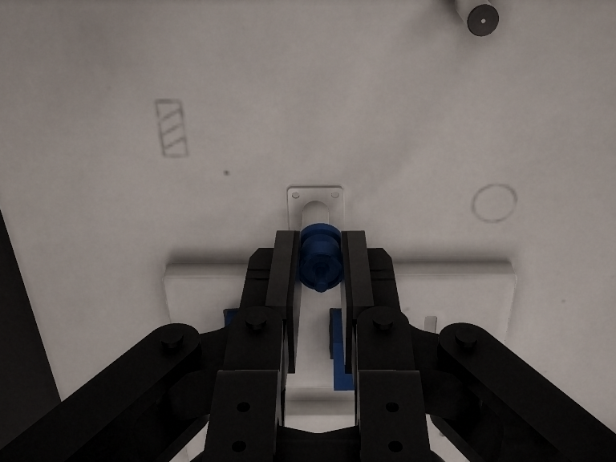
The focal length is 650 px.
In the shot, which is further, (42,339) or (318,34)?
(42,339)

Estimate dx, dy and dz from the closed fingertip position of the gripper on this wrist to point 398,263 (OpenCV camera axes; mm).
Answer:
(27, -1, 31)

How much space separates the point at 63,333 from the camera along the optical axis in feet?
0.789

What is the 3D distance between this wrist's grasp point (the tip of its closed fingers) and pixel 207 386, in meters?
0.053

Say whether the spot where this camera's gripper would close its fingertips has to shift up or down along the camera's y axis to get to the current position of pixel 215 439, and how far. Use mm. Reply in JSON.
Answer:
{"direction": "down", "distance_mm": 25}

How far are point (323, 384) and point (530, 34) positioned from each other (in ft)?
0.453

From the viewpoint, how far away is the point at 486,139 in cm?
19.6

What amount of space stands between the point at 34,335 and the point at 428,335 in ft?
0.541

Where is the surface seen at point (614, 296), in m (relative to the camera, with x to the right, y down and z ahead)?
(0.107, 0.023, 0.226)

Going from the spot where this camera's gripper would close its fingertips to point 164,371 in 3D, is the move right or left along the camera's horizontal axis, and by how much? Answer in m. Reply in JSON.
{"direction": "left", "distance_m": 0.034}

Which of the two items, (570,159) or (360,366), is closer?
(360,366)

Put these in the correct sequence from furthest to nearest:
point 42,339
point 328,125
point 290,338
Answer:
point 42,339, point 328,125, point 290,338

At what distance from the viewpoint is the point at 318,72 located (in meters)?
0.186

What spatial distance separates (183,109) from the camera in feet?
0.633

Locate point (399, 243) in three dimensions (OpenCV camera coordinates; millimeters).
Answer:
(30, 4, 216)

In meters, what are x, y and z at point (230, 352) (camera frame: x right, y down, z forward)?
(-0.017, 0.026, 0.142)

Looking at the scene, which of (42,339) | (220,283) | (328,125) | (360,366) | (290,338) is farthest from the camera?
(42,339)

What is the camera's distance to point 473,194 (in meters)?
0.206

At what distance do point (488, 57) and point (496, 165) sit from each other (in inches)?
1.36

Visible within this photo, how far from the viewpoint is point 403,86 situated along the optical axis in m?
0.188

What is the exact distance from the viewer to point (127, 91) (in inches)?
7.50

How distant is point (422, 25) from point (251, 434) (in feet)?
0.389

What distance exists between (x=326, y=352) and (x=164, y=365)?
0.331 feet

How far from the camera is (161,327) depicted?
0.149m

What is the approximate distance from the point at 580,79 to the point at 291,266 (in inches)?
3.89

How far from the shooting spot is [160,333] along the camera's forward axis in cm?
14.7

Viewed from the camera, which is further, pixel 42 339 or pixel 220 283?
pixel 42 339
